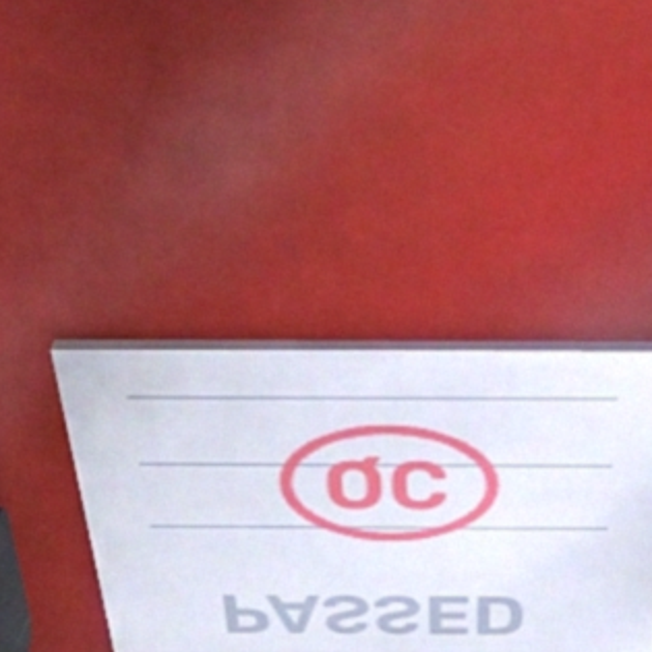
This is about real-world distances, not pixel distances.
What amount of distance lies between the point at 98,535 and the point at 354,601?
0.021 metres

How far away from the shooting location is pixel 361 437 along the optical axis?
0.386 feet

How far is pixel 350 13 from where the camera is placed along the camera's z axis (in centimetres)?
9.9

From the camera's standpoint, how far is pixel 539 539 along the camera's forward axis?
12.2cm

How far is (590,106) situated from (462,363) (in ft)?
0.071

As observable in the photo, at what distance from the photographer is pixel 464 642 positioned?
130mm

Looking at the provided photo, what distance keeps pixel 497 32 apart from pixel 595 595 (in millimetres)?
49

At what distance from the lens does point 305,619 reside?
0.425 ft

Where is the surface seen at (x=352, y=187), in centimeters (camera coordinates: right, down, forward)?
(0.2, -0.9, 10.7)

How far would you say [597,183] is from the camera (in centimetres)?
10.5

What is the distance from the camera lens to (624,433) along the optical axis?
11.5 centimetres

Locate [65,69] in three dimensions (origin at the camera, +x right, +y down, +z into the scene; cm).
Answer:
(-1.7, -1.6, 10.3)

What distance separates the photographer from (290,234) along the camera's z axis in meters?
0.109

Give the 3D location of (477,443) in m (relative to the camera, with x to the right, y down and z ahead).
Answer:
(0.011, 0.009, 0.117)

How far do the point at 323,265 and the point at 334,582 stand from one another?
0.098 feet

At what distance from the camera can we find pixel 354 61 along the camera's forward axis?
10.1 cm
